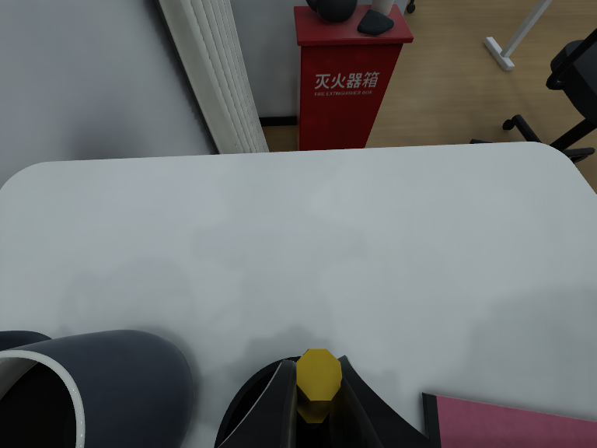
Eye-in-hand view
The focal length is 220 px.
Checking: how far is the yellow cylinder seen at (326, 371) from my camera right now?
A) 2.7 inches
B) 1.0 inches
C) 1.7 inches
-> A
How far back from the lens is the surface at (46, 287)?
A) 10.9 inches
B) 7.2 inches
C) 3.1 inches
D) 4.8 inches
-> B
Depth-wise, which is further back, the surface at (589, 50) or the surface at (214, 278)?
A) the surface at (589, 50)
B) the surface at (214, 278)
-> A
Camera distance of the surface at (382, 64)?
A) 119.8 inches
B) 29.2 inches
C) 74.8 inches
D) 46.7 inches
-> B
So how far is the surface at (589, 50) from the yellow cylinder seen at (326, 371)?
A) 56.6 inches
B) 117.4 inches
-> A
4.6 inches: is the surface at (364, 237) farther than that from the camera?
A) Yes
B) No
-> A
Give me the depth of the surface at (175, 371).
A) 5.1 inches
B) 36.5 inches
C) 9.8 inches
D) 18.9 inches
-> A
